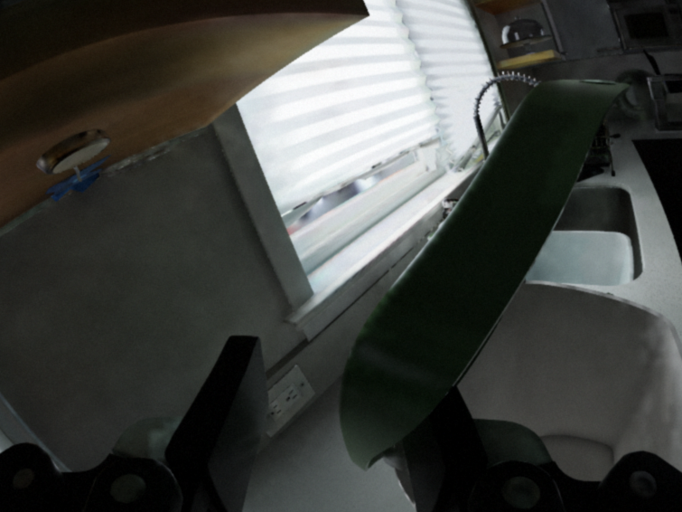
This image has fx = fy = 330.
What's the range from the camera to the cake plate at pixel <524, 42>?
Roughly 119.8 centimeters.
what is distance of the surface at <286, 498> to the camera
Close to 37.8 centimeters.
Now find how far the cake plate at pixel <524, 42> is from the surface at <393, 272>.
roughly 143.7 centimeters
Checking: how far is the surface at <677, 274> from my camera right now?
Somewhere near 41.6 centimeters.
Next: the surface at <48, 379> or the surface at <334, 424>, which is closer to the camera?
The surface at <48, 379> is closer.
How far into the scene is the surface at <393, 272>, counting from the camera?
It's roughly 70.2 centimeters from the lens.
